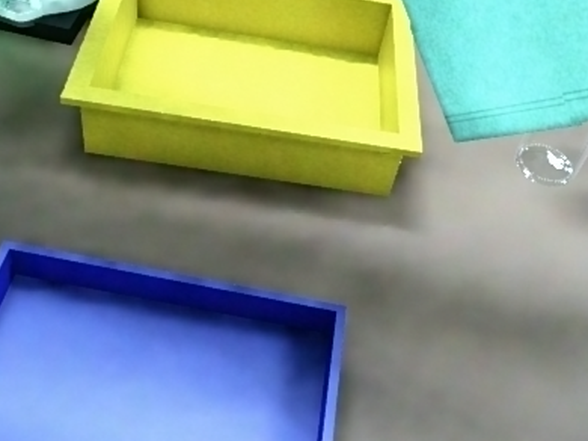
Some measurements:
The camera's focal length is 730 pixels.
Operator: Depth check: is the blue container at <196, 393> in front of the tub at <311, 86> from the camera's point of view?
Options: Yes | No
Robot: Yes
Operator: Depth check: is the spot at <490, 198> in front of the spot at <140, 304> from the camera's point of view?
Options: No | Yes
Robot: No
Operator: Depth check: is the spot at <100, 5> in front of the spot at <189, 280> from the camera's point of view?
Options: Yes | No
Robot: No
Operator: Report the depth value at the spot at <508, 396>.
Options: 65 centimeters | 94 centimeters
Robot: 65 centimeters
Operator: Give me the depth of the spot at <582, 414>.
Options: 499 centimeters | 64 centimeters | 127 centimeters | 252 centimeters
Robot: 64 centimeters
